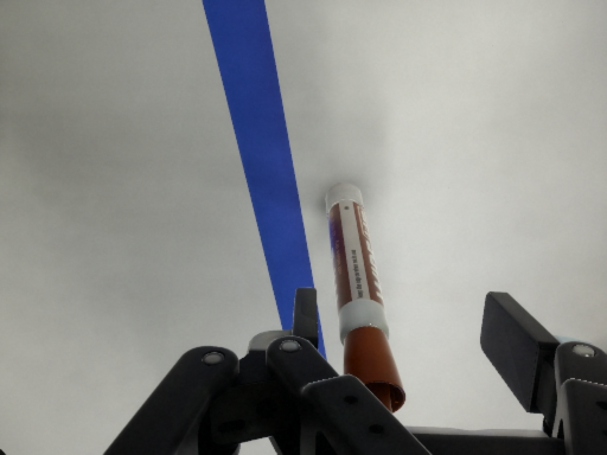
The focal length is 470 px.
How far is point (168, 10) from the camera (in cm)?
18.4
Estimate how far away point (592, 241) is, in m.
0.253
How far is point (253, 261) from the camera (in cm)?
25.8
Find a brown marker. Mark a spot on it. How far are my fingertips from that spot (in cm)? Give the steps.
Where the fingertips would meet: at (396, 311), depth ≈ 16.8 cm
Brown marker: at (364, 300), depth ≈ 16.3 cm
Ahead = object depth − fingertip depth = 16.3 − 16.8 = -0.5 cm
Right of the fingertips ≈ -1.2 cm
Down from the fingertips ≈ -0.5 cm
Total distance = √(ahead² + right² + down²) = √((-0.5)² + (-1.2)² + (-0.5)²) = 1.4 cm
